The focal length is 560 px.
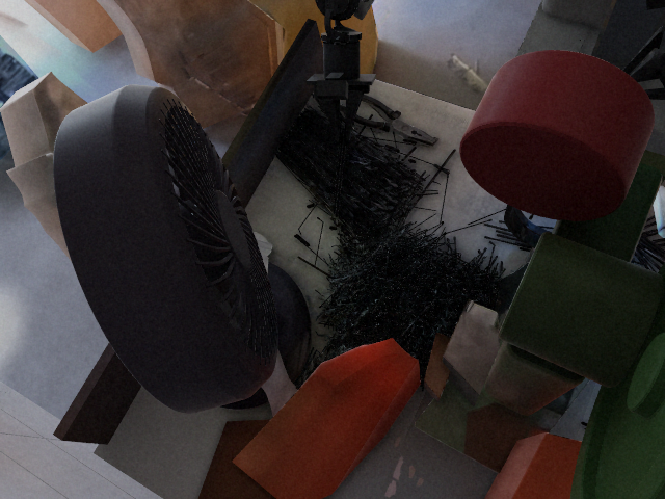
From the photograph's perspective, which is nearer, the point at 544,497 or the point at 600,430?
the point at 600,430

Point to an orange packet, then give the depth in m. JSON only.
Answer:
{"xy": [337, 428], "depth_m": 0.724}

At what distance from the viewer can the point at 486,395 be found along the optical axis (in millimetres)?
746

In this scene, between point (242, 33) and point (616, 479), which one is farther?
point (242, 33)

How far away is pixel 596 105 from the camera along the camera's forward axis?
0.43 meters

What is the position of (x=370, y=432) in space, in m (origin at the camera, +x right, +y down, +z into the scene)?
(0.049, 0.238, 0.733)

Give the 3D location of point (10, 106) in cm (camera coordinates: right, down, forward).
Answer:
(-77.9, -34.6, 136.8)

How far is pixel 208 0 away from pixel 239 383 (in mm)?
1265

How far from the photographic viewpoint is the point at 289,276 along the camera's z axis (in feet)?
2.88

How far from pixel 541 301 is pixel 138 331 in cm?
32.7

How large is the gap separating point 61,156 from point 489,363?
1.729 feet

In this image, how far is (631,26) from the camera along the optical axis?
53.24 inches

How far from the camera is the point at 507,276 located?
82.1cm

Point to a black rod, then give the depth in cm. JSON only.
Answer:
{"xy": [341, 178], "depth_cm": 90.9}

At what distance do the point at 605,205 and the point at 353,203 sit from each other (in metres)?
0.48

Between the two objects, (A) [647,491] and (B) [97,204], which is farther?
(B) [97,204]

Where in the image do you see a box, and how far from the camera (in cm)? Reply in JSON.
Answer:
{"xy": [474, 339], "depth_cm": 71.6}

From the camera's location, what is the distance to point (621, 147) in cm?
43.3

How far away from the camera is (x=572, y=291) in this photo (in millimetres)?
441

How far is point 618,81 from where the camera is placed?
0.44 metres

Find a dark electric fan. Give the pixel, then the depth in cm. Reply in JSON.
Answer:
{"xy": [189, 247], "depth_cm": 47.4}
